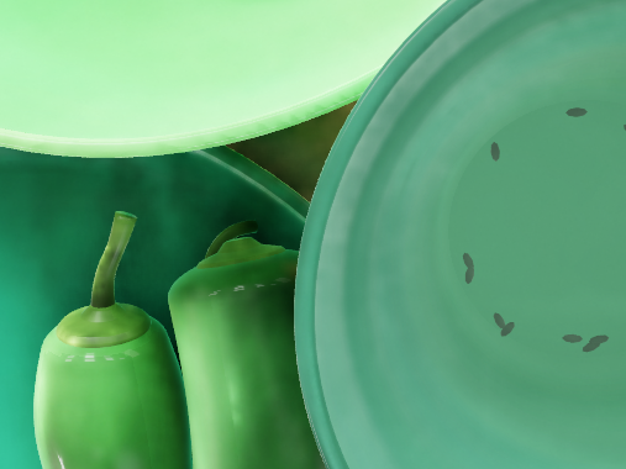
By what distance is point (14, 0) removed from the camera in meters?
0.127

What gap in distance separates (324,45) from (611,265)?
72 mm

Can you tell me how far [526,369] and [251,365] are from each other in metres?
0.055

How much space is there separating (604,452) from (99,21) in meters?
0.115

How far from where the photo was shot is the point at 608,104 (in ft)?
0.435

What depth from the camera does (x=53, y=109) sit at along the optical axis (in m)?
0.099

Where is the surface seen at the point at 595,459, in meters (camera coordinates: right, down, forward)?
(0.043, 0.034, 0.104)

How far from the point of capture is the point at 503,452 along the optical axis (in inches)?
3.91

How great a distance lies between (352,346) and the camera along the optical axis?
0.082m

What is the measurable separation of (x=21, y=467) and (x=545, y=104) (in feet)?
0.442

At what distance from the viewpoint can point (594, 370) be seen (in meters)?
0.133

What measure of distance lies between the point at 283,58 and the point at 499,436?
0.227ft

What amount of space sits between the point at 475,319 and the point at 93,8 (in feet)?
0.316

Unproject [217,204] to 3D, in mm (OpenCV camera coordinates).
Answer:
(-19, -6, 140)

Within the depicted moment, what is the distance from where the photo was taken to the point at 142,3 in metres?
0.138

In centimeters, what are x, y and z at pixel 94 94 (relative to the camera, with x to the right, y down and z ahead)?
(-3.4, -2.2, 10.7)

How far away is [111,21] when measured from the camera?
0.131m

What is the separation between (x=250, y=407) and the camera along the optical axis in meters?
0.110
